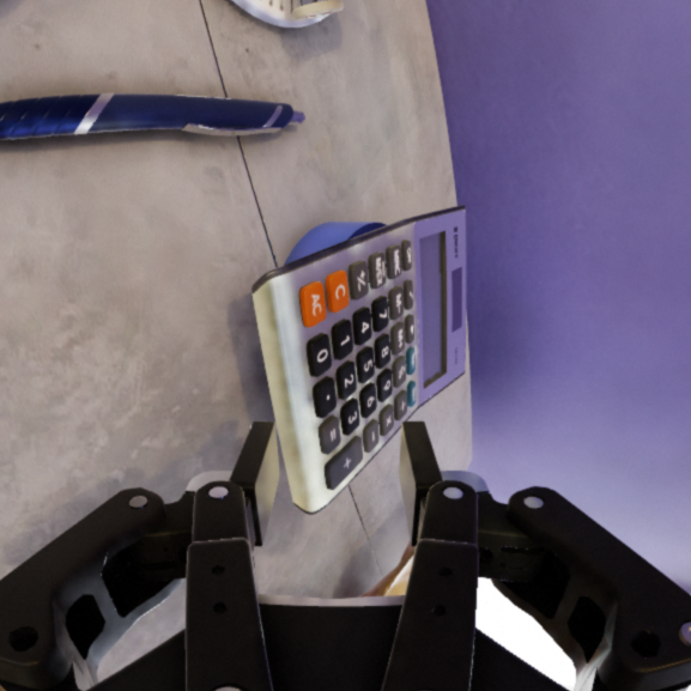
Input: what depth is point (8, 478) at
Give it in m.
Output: Roughly 0.100 metres.
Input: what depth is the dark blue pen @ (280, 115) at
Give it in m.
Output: Roughly 0.157 metres.
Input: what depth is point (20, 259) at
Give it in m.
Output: Roughly 0.097 metres.
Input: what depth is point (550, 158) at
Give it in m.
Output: Roughly 0.318 metres.
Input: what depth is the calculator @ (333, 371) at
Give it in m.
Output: Roughly 0.167 metres.
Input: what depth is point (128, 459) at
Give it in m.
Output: Roughly 0.138 metres.
